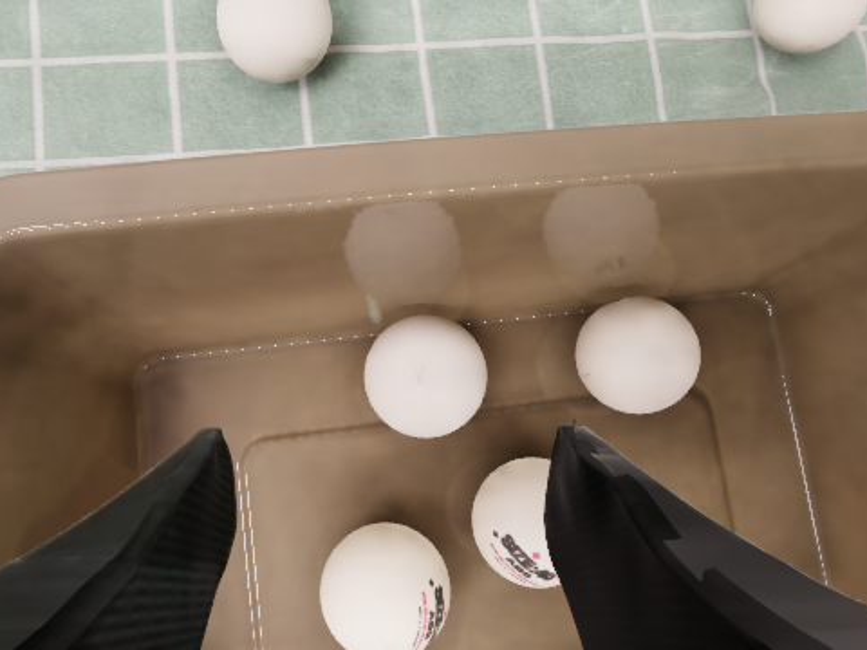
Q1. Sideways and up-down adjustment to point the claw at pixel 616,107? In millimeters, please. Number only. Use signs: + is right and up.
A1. 89, 46

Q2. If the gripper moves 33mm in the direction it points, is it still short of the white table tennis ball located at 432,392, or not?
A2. Yes

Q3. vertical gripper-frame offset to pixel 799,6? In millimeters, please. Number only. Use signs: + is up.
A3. 82

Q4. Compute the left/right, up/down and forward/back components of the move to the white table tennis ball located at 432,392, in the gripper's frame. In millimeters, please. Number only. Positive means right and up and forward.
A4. 11, -27, 78

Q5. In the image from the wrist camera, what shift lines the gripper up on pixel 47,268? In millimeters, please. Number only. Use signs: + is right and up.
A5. -84, 20

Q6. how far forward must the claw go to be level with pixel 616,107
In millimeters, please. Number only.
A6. 183

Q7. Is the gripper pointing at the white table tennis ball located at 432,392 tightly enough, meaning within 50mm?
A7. Yes

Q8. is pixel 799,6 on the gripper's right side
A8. Yes

